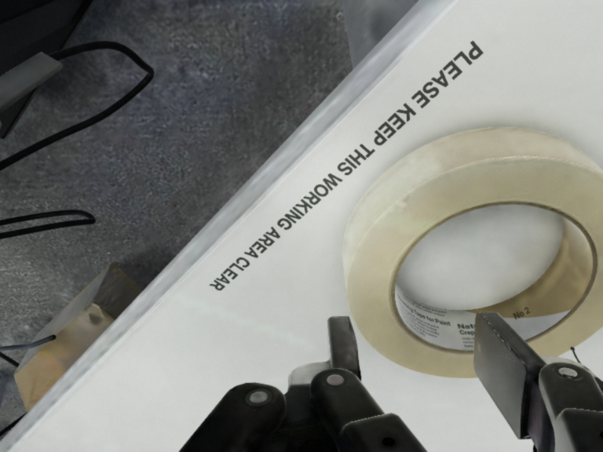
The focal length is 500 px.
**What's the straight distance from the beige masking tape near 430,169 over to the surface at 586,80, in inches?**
2.5 in or so.

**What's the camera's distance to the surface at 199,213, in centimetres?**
It's 109.1 cm away.

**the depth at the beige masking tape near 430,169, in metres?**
Approximately 0.178 m.

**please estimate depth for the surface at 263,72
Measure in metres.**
Approximately 0.914 m.

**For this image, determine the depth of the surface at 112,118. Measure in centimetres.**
96.6 cm or so.

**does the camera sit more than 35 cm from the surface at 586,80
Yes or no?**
no

